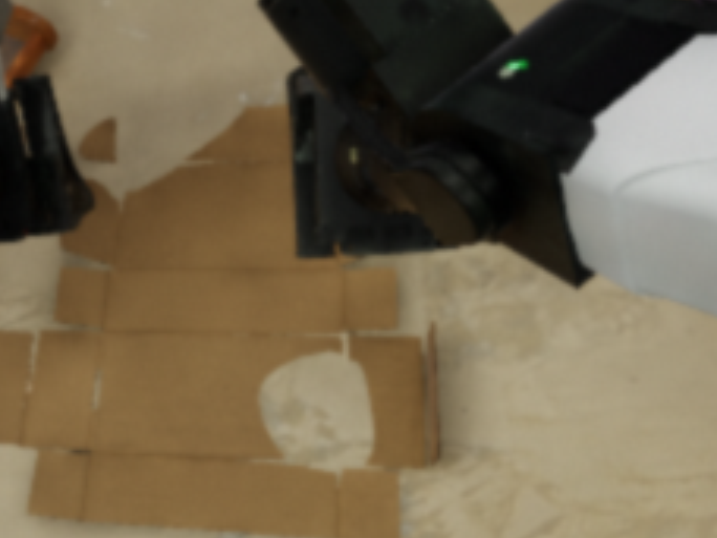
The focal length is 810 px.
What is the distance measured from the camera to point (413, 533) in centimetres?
54.6

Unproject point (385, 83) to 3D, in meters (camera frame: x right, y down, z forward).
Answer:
(0.006, -0.066, 0.298)

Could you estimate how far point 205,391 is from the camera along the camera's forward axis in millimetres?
574

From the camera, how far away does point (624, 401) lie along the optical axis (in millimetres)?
580

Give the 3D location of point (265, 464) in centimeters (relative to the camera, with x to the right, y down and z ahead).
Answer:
(-6.8, 13.4, 55.8)

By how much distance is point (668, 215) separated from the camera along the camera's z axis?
22.3cm

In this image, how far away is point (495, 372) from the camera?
58.4 cm

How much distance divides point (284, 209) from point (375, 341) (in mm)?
122

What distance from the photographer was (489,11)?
0.310m

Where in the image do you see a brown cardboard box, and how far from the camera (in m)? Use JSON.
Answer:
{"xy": [187, 275], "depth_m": 0.603}

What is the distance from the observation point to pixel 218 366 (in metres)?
0.581

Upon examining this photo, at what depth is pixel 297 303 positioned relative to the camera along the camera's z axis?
0.597 meters
